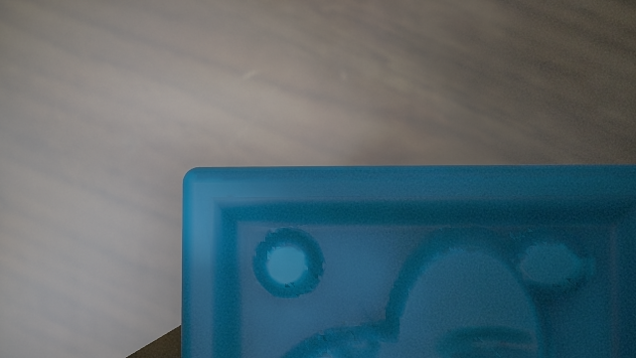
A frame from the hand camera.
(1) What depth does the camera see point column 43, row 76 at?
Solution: 193 mm
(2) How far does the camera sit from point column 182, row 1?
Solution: 192 mm
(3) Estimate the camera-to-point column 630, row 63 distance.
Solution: 188 mm
